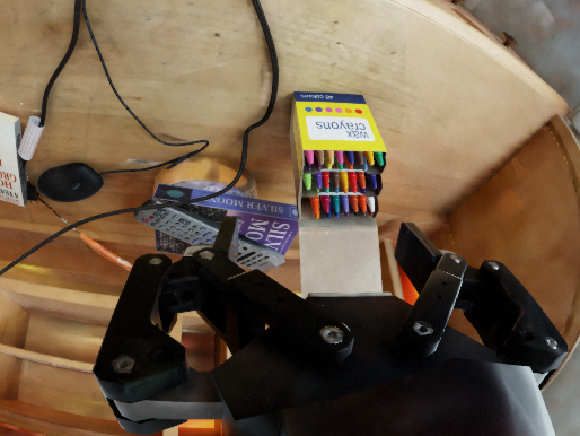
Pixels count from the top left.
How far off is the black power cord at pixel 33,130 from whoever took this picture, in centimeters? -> 24.6 centimeters
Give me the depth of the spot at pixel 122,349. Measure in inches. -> 2.6 inches
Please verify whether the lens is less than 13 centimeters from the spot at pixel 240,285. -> yes
